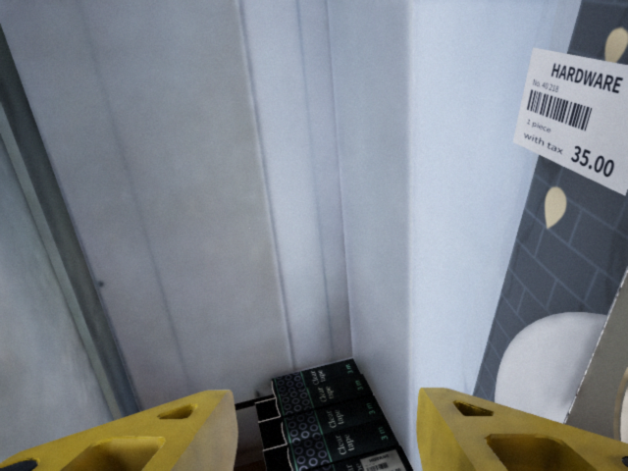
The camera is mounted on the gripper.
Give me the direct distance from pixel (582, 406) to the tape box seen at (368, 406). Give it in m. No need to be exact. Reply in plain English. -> Between pixel (582, 406) and the tape box seen at (368, 406), the distance is 0.46 m.
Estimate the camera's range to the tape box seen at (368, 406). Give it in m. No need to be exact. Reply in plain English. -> From where the picture was taken, the tape box seen at (368, 406) is about 0.54 m away.
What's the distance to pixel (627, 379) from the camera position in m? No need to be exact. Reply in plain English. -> From the lens, pixel (627, 379) is about 0.10 m away.
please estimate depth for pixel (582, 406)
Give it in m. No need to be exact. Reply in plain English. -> Along the camera's viewing axis, pixel (582, 406) is 0.11 m out.
